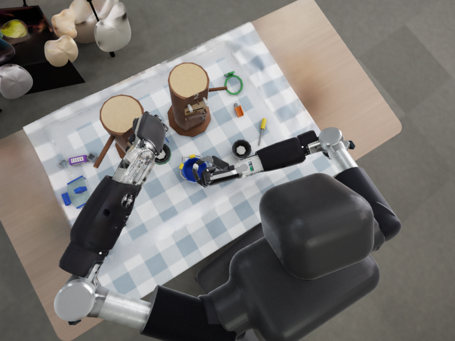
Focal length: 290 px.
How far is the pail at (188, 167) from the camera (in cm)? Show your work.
Real span ≈ 8.1 cm
Edges: (186, 178), (192, 154)
Span in the image = √((192 - 186)² + (178 - 154)²) = 25 px
Distance from the camera = focal length × real span / span in the image = 290 × 8.1 / 25 = 94.0 cm
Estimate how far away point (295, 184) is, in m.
0.488
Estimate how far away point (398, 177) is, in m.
1.884
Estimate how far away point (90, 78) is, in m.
1.790
